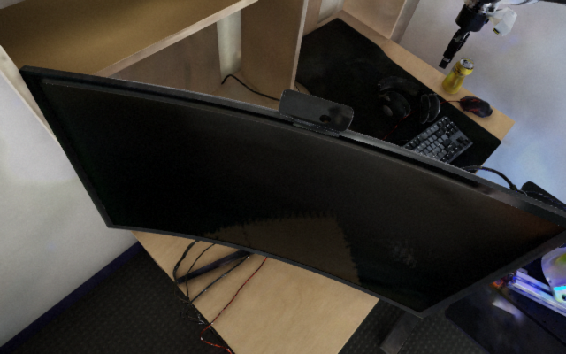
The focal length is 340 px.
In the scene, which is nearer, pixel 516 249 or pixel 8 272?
pixel 516 249

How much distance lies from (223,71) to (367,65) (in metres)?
0.546

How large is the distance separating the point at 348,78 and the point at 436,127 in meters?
0.359

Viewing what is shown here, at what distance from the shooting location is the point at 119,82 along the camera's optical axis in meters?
0.429

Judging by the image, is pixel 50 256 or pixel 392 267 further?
pixel 50 256

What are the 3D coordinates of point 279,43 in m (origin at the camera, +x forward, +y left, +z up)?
(0.946, 0.009, 0.373)

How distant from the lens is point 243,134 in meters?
0.474

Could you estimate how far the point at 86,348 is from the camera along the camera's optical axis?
1402 mm

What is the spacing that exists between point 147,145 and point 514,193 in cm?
50.9

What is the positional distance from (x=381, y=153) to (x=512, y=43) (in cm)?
136.2

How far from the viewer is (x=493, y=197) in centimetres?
43.0

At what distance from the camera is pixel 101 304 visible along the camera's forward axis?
4.882 ft

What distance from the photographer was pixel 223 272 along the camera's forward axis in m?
0.868

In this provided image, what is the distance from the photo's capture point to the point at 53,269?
1.220 metres

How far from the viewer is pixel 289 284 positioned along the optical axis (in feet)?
2.856

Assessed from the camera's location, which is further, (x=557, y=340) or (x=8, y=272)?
(x=8, y=272)

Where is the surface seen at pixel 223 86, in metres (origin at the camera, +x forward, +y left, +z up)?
(1.163, 0.205, 0.312)
